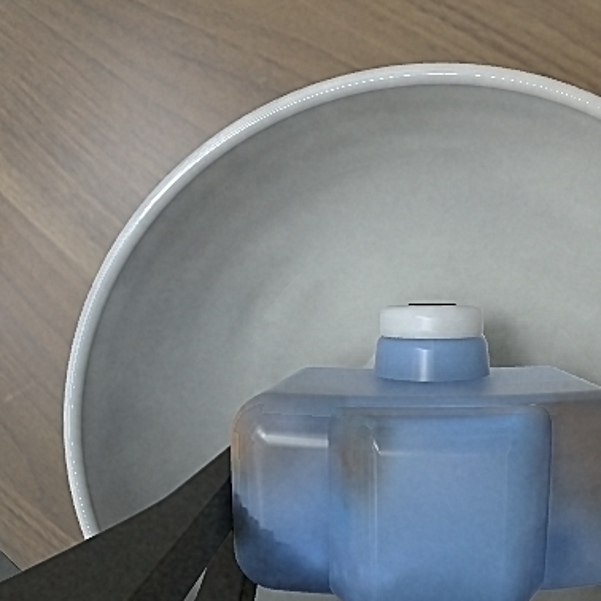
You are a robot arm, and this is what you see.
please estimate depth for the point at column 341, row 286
14.8 cm
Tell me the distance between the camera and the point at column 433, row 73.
9.6 cm
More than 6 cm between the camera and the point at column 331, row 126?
yes
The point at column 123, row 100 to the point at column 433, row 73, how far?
11.6 cm
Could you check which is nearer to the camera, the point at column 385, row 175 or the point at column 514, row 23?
the point at column 385, row 175
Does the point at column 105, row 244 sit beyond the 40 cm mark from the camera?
no
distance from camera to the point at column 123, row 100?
17.7 cm
